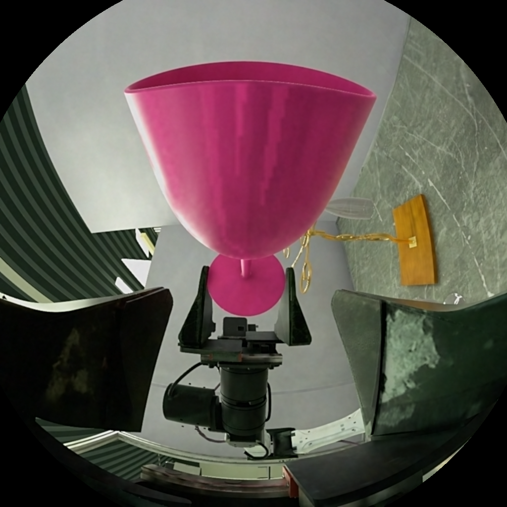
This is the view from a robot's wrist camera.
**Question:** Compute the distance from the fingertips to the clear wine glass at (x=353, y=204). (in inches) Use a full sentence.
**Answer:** From the end effector fingertips to the clear wine glass at (x=353, y=204) it is 16.0 in.

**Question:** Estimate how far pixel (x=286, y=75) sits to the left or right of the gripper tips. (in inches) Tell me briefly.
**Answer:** Measured left/right from the fingertips, pixel (x=286, y=75) sits 0.6 in right.

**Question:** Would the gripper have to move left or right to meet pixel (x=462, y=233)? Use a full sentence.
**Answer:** Aligning the TCP with pixel (x=462, y=233) requires a shift to the right.

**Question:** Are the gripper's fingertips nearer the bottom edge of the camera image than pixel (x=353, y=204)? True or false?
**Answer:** True.

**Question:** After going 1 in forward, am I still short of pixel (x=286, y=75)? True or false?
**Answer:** True.

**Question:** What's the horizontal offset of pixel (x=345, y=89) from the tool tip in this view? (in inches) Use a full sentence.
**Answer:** The lateral offset of pixel (x=345, y=89) from the gripper fingertips is 1.5 in right.

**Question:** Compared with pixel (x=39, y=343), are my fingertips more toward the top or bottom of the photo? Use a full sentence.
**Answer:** The fingertips are closer to the top edge than pixel (x=39, y=343).

